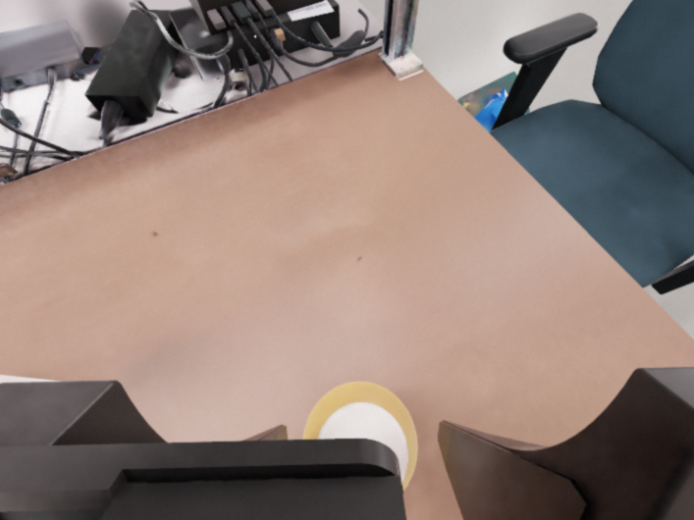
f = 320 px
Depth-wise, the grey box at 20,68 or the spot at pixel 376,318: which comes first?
spot at pixel 376,318
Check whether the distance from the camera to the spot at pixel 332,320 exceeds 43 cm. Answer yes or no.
No.
